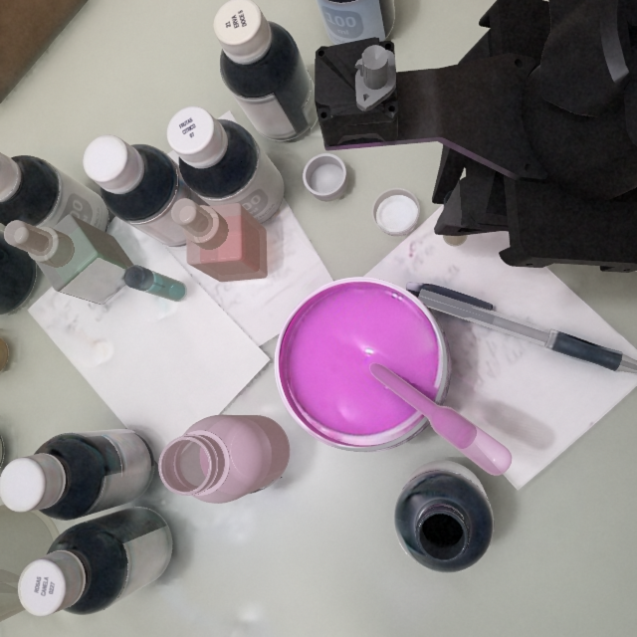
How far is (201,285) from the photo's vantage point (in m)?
0.409

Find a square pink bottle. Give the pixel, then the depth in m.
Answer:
(245, 242), 0.357 m

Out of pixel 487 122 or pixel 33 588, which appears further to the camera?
pixel 33 588

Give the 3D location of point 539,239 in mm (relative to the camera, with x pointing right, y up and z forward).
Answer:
(77, 28, 207)

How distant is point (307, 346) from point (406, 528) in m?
0.108

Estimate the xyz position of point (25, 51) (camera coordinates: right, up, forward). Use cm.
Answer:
(-22.5, 20.5, 45.6)

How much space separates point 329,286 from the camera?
32.0cm

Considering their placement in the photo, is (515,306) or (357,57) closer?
(357,57)

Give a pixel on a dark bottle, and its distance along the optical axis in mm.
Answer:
(439, 531), 351 mm

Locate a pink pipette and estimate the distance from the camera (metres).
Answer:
(449, 424), 0.277 metres

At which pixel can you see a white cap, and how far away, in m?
[399, 214], 0.386 m

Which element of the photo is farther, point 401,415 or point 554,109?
point 401,415

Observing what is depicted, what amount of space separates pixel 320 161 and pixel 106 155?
5.44 inches

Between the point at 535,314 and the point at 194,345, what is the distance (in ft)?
0.722

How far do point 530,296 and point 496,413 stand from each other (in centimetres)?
7.4

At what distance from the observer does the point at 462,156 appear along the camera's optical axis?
264mm

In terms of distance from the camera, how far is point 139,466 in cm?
37.3

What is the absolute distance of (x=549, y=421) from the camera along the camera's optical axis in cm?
34.7

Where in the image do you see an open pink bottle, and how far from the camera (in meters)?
(232,464), 0.296 meters

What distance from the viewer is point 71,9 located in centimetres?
46.1

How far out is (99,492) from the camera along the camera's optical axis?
0.334 metres

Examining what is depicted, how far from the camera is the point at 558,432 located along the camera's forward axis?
0.345m
